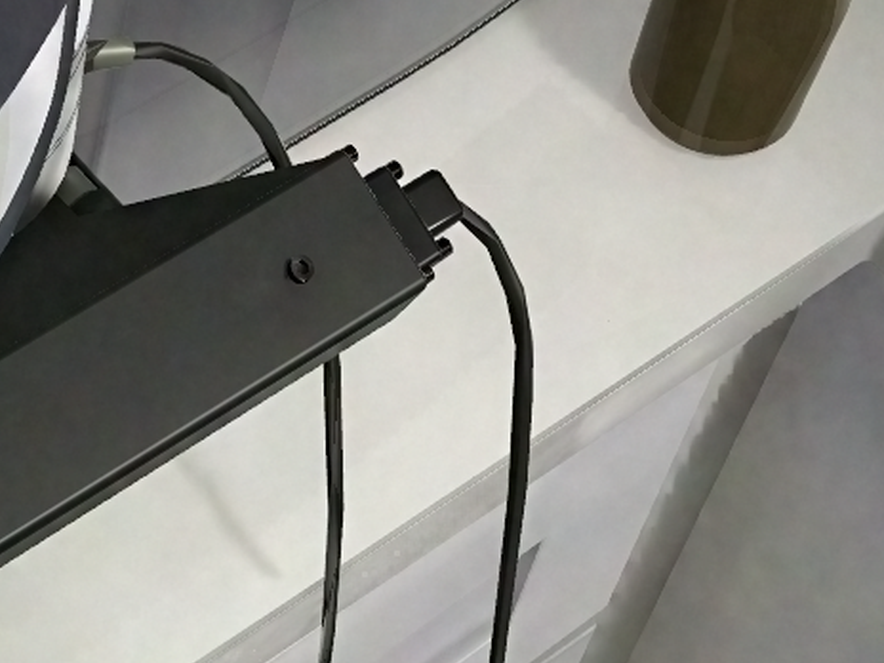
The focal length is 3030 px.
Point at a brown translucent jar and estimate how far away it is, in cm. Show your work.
Location: (745, 14)
Endpoints: (649, 2), (824, 60)
Size in pixels = sqrt((824 - 649)^2 + (60 - 2)^2) = 184 px
Real size: about 6.1 cm
Distance from the camera = focal length * real size / size in pixels = 3030 * 6.1 / 184 = 100.5 cm
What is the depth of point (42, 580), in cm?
91.0
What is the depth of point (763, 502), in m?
1.245
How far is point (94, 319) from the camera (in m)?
0.639
